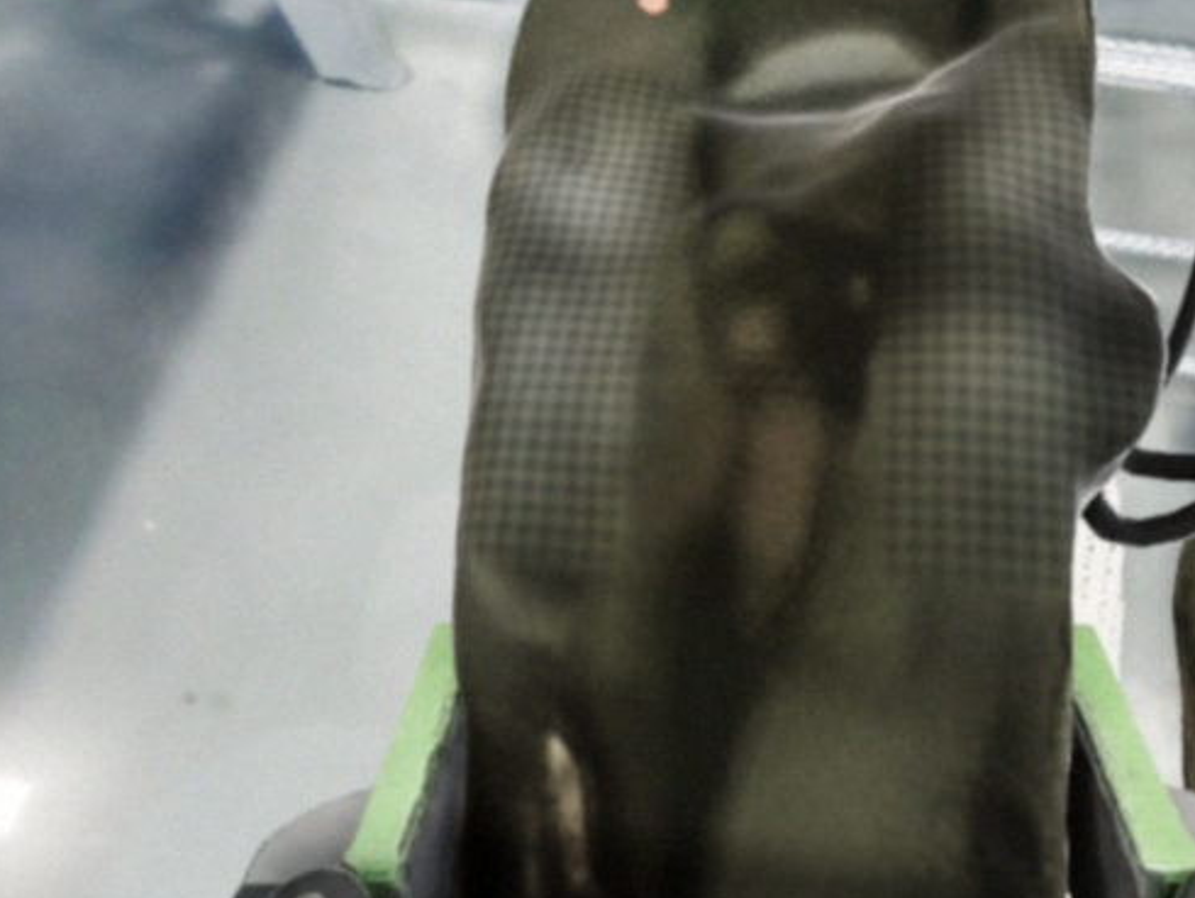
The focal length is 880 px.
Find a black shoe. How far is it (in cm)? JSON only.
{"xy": [806, 186], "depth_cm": 13.7}
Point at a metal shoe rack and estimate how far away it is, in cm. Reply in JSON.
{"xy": [1164, 64], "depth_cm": 26.9}
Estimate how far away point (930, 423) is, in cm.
11.2
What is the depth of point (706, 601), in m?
0.114
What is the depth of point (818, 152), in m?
0.143
